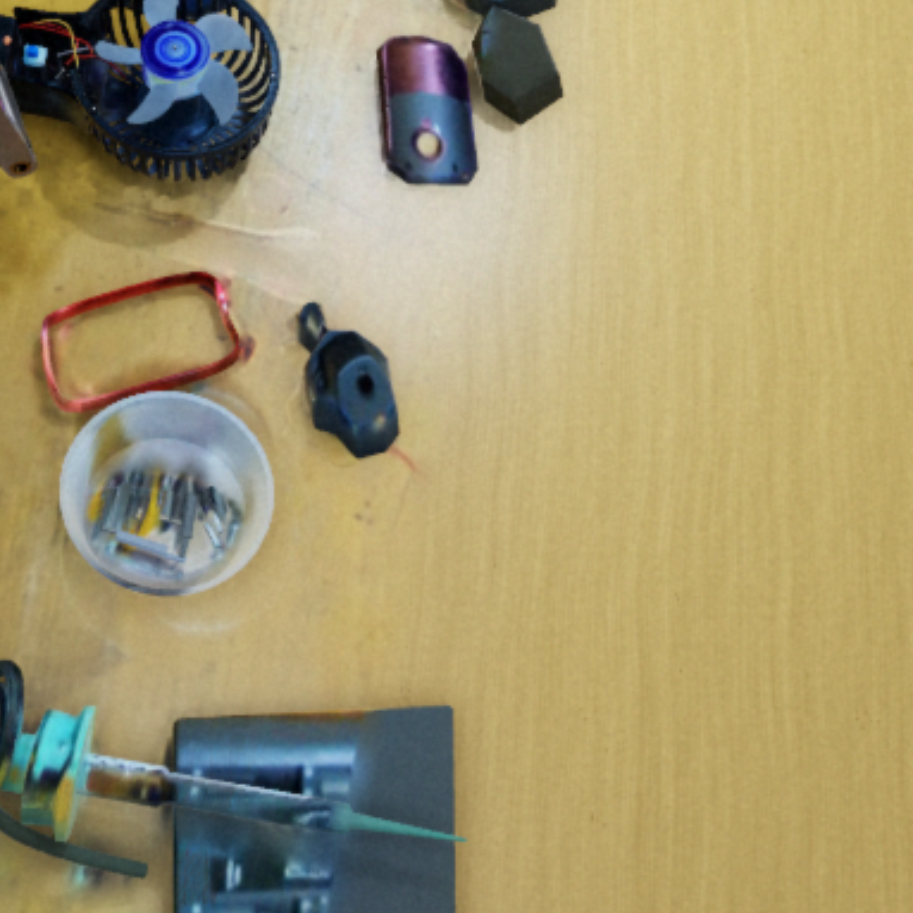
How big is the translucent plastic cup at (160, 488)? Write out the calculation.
Physical size ≈ 6.8 cm
Endpoints: (91, 419), (240, 568)
Size in the image = sqrt((240 - 91)^2 + (568 - 419)^2) = 211 px
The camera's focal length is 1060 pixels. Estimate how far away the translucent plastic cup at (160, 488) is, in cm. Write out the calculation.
Depth = focal length * physical size / size in the image = 1060 * 6.8 / 211 = 34.2 cm
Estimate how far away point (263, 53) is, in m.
0.400
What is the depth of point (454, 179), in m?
0.423
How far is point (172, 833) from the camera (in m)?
0.344
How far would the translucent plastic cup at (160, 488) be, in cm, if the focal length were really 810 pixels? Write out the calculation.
Depth = focal length * physical size / size in the image = 810 * 6.8 / 211 = 26.1 cm
